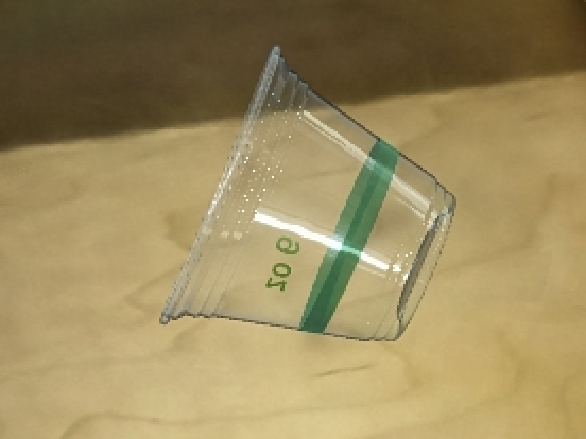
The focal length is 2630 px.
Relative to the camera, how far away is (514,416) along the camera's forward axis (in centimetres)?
85.6

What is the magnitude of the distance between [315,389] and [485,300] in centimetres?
7.3

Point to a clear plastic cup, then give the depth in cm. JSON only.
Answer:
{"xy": [332, 194], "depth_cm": 83.1}

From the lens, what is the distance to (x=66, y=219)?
92.1 centimetres

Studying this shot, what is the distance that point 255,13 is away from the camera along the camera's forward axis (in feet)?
3.32

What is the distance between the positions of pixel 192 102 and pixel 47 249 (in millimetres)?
94

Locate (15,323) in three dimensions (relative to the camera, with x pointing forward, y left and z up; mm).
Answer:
(881, 93, -35)

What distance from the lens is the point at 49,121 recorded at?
959mm

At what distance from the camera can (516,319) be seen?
2.921 feet

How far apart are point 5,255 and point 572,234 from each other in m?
0.20

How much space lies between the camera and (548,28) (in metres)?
1.01

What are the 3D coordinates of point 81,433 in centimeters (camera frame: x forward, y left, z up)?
(84.5, 6.8, -6.9)

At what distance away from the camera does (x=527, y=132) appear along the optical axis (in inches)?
37.93

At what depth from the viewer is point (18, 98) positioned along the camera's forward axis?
969mm
